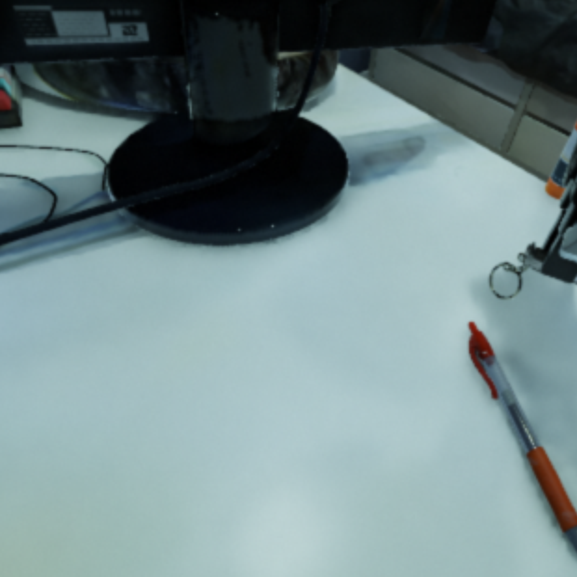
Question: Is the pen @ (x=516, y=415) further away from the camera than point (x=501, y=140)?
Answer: no

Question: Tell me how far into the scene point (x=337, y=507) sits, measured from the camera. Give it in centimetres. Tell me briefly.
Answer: 25 cm or so.

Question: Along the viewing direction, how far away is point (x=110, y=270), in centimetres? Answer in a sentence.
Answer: Point (x=110, y=270) sits about 35 cm away.

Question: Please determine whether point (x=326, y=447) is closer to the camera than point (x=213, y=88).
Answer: yes

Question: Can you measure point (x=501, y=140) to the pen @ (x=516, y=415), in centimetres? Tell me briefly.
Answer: About 171 cm.

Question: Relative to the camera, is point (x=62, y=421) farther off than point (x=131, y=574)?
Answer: yes

